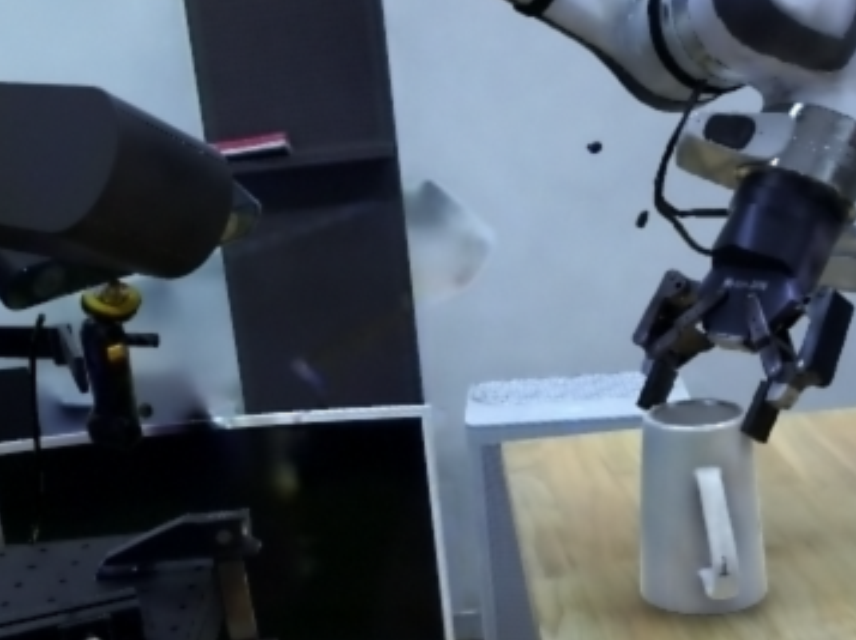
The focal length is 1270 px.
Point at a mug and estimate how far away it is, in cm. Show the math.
Location: (718, 516)
Endpoints: (703, 397), (703, 616)
Span in pixels = 616 - 397 = 219 px
True span ≈ 14.7 cm
Depth = focal length * true span / span in pixels = 1270 * 14.7 / 219 = 85.2 cm
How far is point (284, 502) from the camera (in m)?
2.032
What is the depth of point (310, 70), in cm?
204.7
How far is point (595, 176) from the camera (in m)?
2.095
